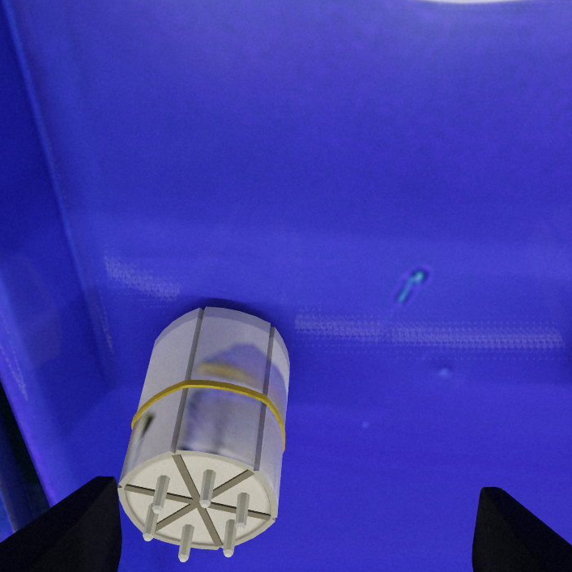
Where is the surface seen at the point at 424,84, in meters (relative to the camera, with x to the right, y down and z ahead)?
(0.033, -0.048, 0.169)

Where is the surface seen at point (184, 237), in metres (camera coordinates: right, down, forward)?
(-0.028, -0.014, 0.200)

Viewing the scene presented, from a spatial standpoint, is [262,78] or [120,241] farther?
[120,241]

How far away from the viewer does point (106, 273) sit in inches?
8.34

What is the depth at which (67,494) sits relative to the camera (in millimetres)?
232

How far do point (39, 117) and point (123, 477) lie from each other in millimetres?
92

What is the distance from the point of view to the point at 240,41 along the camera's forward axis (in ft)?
0.545

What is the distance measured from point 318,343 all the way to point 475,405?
0.057m

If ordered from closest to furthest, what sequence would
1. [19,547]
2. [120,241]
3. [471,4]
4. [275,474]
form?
[19,547] → [471,4] → [275,474] → [120,241]

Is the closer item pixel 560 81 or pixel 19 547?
pixel 19 547

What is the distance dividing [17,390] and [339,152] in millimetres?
111

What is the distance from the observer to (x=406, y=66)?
0.167 metres

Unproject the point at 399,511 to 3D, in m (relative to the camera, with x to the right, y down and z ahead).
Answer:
(0.042, 0.084, 0.269)

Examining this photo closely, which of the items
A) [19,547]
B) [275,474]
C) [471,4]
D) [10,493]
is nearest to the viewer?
[19,547]

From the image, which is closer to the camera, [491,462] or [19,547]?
[19,547]

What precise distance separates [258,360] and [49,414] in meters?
0.066

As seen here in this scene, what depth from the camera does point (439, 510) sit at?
26.8 cm

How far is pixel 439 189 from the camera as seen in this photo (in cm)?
18.5

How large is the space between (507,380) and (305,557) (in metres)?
0.122

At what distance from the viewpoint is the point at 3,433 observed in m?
0.219

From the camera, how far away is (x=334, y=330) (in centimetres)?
21.5

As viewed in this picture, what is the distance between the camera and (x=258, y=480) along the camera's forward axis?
0.175 metres

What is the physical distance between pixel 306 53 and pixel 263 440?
0.095 m
